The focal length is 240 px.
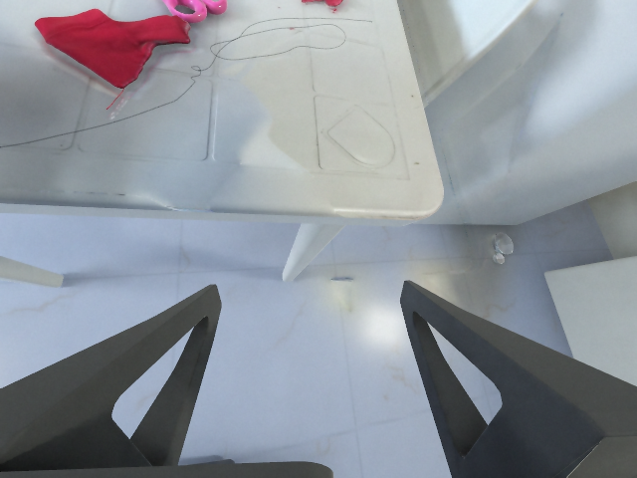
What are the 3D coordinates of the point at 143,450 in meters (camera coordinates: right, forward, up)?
(-0.057, 0.078, -0.069)

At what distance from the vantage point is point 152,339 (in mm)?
70

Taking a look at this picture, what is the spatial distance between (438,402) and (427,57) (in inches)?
29.22

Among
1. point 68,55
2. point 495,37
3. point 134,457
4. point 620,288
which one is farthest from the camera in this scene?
point 620,288

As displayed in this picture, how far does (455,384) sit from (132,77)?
31.1 centimetres

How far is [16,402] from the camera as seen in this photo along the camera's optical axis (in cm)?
4.6

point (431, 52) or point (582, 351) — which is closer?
point (431, 52)

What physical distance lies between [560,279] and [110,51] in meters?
1.687

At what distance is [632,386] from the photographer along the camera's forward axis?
48 mm

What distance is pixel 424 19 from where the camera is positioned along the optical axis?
1.964ft

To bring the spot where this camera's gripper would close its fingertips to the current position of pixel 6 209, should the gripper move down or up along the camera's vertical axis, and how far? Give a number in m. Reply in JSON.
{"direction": "up", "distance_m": 0.049}

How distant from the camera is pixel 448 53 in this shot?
1.719 ft

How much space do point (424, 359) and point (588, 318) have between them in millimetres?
1528

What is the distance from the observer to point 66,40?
0.656 feet

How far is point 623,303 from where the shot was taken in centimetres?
96.3

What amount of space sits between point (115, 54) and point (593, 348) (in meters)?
1.723

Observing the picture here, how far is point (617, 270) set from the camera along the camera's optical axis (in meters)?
0.981

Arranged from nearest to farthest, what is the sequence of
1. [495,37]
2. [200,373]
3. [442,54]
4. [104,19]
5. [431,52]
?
[200,373] → [104,19] → [495,37] → [442,54] → [431,52]

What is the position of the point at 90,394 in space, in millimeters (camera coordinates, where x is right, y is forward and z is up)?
(-49, 52, -33)

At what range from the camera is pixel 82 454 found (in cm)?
5.0

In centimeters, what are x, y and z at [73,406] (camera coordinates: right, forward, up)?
(-4.9, 4.8, -3.3)

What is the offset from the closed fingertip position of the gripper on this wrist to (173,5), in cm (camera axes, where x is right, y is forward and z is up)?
(-14.1, 12.3, 25.9)

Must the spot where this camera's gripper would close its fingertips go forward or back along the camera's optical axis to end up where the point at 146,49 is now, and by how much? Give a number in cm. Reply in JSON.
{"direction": "forward", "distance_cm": 9.8}

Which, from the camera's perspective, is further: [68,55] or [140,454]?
[68,55]

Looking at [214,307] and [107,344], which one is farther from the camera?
[214,307]

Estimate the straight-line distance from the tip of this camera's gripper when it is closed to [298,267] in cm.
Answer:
54.5

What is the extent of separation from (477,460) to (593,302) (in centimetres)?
152.4
